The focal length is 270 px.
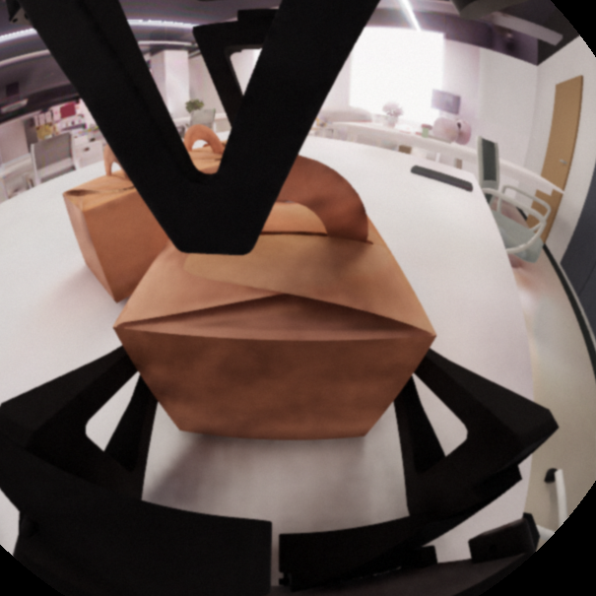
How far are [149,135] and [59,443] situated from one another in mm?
70

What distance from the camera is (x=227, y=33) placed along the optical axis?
0.240ft

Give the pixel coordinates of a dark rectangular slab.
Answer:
(458, 182)

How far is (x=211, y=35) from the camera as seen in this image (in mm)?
73

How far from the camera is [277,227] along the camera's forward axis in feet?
0.341

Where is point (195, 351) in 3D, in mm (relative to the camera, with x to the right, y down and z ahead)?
(-29, 16, 71)

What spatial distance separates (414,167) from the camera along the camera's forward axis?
595 millimetres

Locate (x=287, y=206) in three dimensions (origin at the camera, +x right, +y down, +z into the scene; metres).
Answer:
(-0.005, -0.044, 0.124)

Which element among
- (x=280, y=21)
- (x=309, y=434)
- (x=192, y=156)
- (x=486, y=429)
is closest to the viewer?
(x=280, y=21)

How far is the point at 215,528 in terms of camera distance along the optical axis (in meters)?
0.030

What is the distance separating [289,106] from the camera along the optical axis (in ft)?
0.089

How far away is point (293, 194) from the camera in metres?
0.088

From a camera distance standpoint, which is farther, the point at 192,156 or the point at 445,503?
the point at 192,156

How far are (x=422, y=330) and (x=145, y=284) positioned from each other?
0.087 meters

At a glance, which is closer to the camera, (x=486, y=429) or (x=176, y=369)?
(x=486, y=429)

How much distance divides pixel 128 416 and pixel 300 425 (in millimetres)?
71

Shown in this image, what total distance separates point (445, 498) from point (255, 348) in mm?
80

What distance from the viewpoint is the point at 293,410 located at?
97mm
